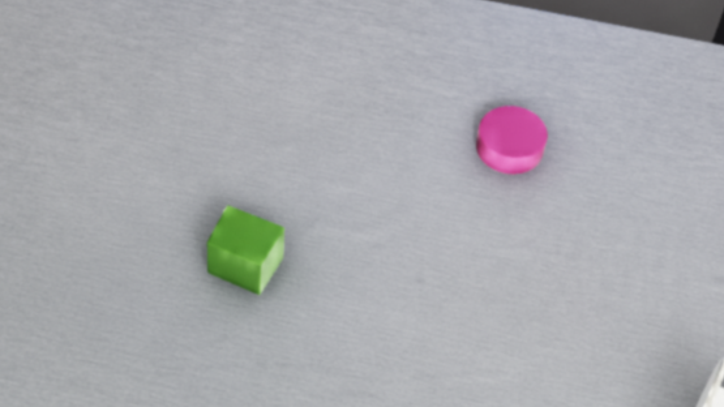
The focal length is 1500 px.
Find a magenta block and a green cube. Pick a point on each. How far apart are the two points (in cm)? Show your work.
Magenta block: pixel (500, 137), depth ≈ 76.4 cm
Green cube: pixel (249, 241), depth ≈ 70.9 cm
Gap across the image ≈ 13.7 cm
Depth gap = 76.4 − 70.9 = 5.5 cm
Distance = √(gap across the image² + depth gap²) = √(13.7² + 5.5²) = 14.8 cm
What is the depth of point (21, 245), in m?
0.737
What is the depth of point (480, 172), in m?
0.769
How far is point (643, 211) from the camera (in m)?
0.755
